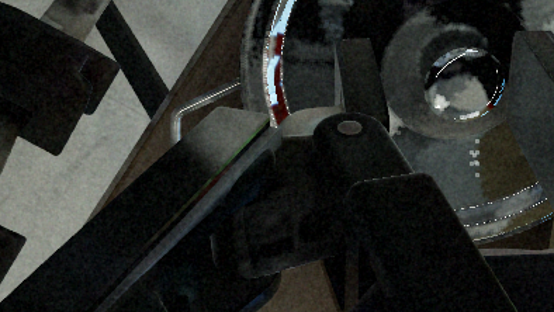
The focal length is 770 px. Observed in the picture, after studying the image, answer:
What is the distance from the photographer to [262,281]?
0.13 metres

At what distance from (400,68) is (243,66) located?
1.40 inches

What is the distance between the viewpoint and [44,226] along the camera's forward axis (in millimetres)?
1108

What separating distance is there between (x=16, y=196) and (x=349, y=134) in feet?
3.38

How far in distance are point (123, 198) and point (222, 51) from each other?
11.3 cm

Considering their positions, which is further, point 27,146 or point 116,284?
point 27,146

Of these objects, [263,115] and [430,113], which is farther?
[430,113]

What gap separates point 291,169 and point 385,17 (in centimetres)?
6.1

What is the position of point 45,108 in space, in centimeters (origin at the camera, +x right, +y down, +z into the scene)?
(-7.2, -1.5, 24.5)

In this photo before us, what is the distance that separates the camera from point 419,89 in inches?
7.07

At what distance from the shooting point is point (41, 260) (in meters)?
1.14

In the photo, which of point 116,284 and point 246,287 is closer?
point 116,284

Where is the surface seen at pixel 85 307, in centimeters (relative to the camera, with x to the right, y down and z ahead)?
(-2.1, 1.7, 8.5)

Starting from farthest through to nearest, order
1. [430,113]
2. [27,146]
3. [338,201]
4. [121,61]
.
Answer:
[27,146]
[121,61]
[430,113]
[338,201]

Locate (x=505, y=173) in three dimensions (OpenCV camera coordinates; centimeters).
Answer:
(5.8, 0.4, 19.4)

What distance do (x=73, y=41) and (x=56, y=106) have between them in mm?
36

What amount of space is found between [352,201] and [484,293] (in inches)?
0.98

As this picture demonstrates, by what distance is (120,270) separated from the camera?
90 mm

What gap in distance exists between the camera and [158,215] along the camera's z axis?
0.324 feet

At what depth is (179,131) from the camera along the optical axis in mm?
193

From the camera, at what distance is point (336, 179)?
113mm

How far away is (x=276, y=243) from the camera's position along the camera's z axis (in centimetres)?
12.4

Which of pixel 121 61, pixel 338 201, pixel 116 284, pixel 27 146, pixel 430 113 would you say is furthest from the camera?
pixel 27 146
